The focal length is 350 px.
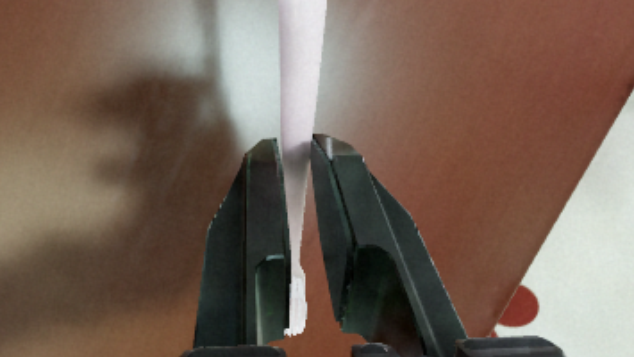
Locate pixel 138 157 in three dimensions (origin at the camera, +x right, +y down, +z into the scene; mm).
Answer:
(-121, -14, 220)

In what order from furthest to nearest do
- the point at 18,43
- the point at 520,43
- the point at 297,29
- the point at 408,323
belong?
the point at 520,43, the point at 18,43, the point at 297,29, the point at 408,323

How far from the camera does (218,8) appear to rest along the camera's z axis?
21.2 centimetres

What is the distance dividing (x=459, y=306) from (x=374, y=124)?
0.608ft

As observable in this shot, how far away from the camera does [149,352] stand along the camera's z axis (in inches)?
10.11

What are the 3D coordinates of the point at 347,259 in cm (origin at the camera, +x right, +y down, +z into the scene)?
(0.4, 1.4, 6.3)

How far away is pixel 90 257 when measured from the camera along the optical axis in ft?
0.743

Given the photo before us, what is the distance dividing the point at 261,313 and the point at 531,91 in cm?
30.8

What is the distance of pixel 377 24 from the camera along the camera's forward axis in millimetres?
246

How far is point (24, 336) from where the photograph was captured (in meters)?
0.226

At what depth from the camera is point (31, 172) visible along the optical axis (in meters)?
0.202

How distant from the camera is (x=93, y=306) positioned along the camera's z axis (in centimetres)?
23.6

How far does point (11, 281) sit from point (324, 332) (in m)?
0.231

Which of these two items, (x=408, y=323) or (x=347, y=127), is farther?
(x=347, y=127)

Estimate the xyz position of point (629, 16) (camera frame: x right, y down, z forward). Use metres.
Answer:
(0.247, -0.132, 0.309)

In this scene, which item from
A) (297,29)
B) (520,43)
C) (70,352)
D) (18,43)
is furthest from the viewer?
(520,43)

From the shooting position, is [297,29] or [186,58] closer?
[297,29]

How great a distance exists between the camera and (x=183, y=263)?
9.74 inches

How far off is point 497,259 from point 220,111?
26.9 centimetres

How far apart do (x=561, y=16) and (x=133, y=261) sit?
1.216ft

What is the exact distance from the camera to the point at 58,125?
200mm

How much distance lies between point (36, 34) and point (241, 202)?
8.17 inches

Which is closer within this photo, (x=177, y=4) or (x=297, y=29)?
(x=297, y=29)
